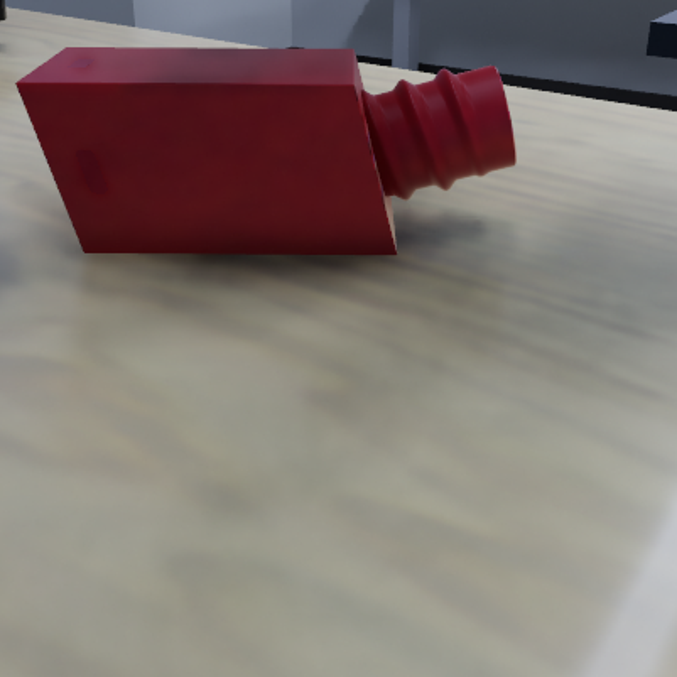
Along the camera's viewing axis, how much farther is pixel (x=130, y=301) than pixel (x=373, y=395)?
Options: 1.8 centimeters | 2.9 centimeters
2.9 centimeters

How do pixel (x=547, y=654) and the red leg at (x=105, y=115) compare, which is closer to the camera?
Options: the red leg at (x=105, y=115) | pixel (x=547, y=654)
pixel (x=547, y=654)

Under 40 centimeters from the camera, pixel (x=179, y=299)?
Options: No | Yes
Yes

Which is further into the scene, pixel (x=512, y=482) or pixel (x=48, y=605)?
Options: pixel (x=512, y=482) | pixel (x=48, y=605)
pixel (x=512, y=482)

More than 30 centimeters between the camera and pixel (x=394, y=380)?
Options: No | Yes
No

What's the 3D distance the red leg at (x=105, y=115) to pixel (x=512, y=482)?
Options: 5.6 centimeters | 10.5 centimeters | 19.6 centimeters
10.5 centimeters

